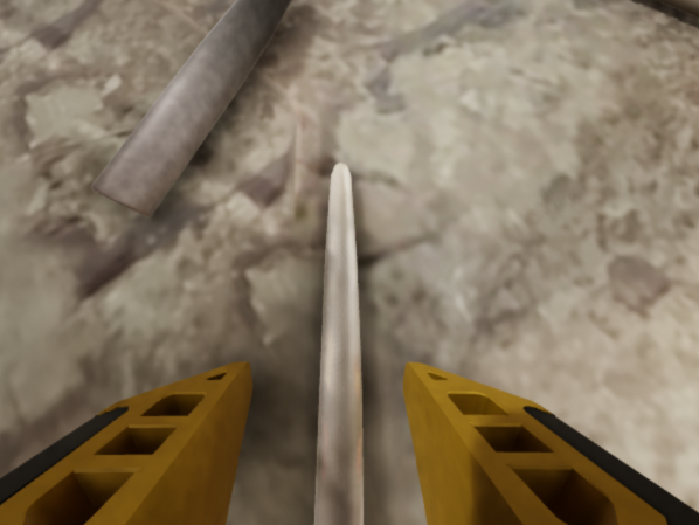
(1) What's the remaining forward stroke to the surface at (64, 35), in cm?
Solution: In the pointing direction, the distance still to close between the jaws and the surface at (64, 35) is 10.9 cm.
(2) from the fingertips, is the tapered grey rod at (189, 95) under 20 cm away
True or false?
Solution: True.
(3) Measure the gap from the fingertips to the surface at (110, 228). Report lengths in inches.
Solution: The separation between the fingertips and the surface at (110, 228) measures 4.8 in.
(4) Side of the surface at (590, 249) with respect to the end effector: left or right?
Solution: To center on the surface at (590, 249), the arm must translate right.
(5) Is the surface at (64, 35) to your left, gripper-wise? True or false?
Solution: True.
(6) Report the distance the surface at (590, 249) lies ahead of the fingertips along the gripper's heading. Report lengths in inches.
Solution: In the pointing direction, the distance still to close between the jaws and the surface at (590, 249) is 1.5 in.
